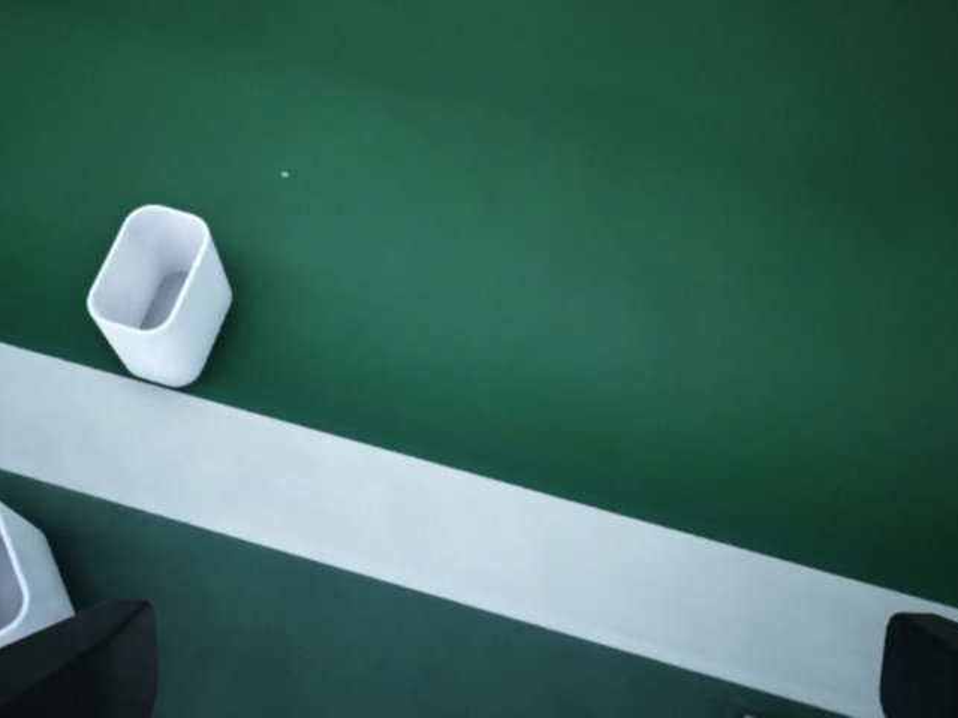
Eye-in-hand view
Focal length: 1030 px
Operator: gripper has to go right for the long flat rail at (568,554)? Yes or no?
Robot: yes
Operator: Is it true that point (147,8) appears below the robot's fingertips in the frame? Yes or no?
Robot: no
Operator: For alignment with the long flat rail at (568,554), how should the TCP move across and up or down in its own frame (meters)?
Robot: right: 0.029; down: 0.076
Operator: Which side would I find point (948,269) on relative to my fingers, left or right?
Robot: right
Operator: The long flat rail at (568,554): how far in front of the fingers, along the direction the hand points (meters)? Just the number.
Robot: 0.199
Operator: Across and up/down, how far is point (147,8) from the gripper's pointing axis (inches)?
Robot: left: 5.0; up: 3.8
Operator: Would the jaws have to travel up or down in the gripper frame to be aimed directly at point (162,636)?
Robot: down
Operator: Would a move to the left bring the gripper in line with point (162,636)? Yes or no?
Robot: yes
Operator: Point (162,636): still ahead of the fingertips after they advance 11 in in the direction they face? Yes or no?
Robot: no
